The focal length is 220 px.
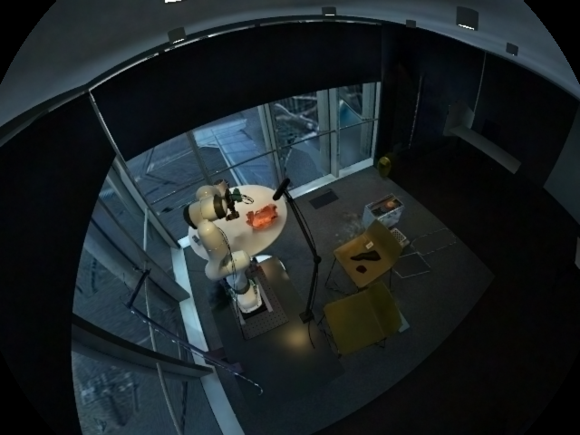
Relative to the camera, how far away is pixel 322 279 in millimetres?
2510

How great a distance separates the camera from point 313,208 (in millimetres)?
3308

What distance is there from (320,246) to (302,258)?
30.0cm

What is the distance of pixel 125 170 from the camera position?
6.385 ft

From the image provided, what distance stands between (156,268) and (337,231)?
2301 millimetres

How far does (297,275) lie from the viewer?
2584 millimetres

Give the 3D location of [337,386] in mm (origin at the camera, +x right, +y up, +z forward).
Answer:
(463, -1644, 1663)

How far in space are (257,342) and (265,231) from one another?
0.840 metres

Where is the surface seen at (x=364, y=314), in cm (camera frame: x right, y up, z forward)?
(57.3, -74.7, 150.6)

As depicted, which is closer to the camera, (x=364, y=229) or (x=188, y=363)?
(x=188, y=363)

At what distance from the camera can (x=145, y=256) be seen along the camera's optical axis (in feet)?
5.850

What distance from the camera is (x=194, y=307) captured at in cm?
239.6

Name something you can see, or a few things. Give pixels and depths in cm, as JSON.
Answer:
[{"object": "yellow seat", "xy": [383, 247], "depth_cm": 183.0}, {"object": "orange container", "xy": [268, 217], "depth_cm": 181.0}]

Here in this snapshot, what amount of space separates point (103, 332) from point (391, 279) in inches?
108.08

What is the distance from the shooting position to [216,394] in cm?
166.9

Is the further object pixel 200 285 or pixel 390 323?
pixel 200 285

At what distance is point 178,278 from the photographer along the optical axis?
2703mm

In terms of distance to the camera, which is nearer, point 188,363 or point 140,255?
point 188,363
